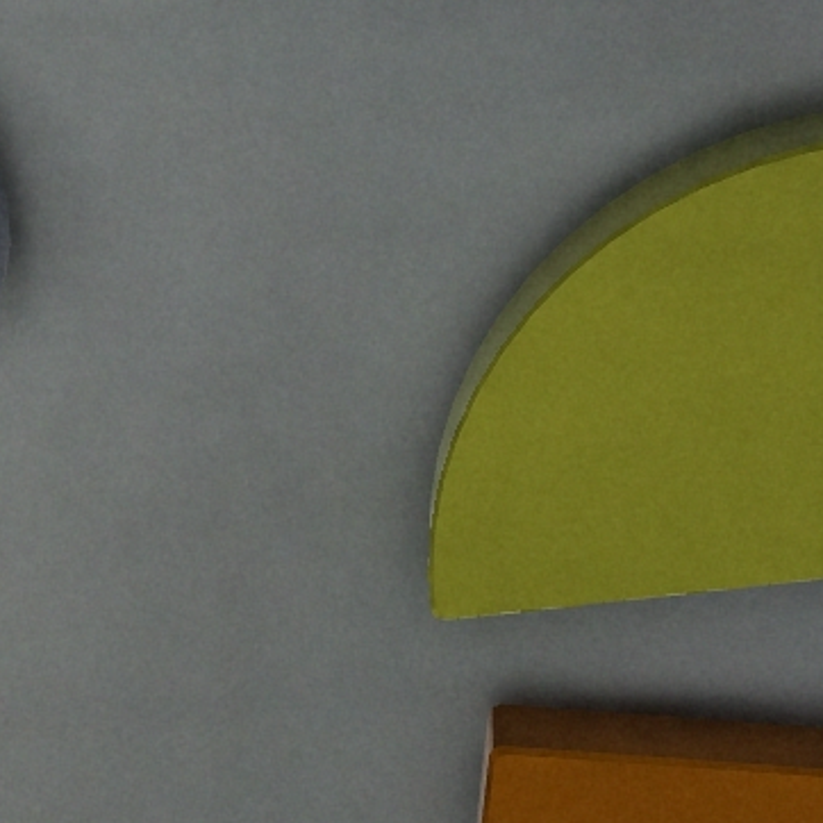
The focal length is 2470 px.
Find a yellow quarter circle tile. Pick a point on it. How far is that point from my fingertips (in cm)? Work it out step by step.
Where the fingertips would meet: pixel (394, 494), depth ~ 7.5 cm
Yellow quarter circle tile: pixel (649, 362), depth ~ 13.1 cm
Ahead = object depth - fingertip depth = 13.1 - 7.5 = 5.6 cm
Right of the fingertips ~ 1.1 cm
Down from the fingertips ~ 0.0 cm
Straight-line distance = sqrt(ahead**2 + right**2 + down**2) = sqrt(5.6**2 + 1.1**2 + 0.0**2) = 5.7 cm
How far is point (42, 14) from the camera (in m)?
0.128
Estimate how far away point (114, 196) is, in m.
0.132
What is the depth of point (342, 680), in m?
0.143
